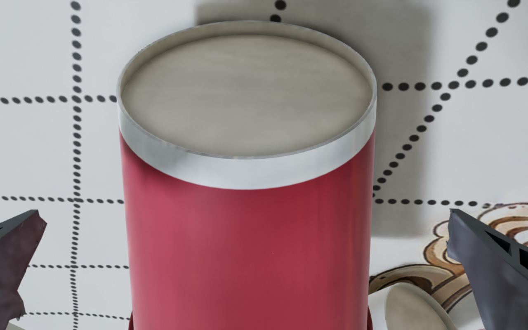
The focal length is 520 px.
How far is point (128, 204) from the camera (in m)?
0.13
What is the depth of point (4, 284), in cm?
9.1
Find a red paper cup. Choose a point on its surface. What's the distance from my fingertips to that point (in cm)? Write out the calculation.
Where the fingertips would meet: pixel (246, 242), depth ≈ 11.0 cm
Red paper cup: pixel (299, 116), depth ≈ 12.0 cm
Forward = object depth − fingertip depth = 12.0 − 11.0 = 1.0 cm
Right of the fingertips ≈ 1.2 cm
Down from the fingertips ≈ -2.8 cm
Straight-line distance = √(forward² + right² + down²) = √(1.0² + 1.2² + (-2.8)²) = 3.2 cm
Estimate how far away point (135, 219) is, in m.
0.13
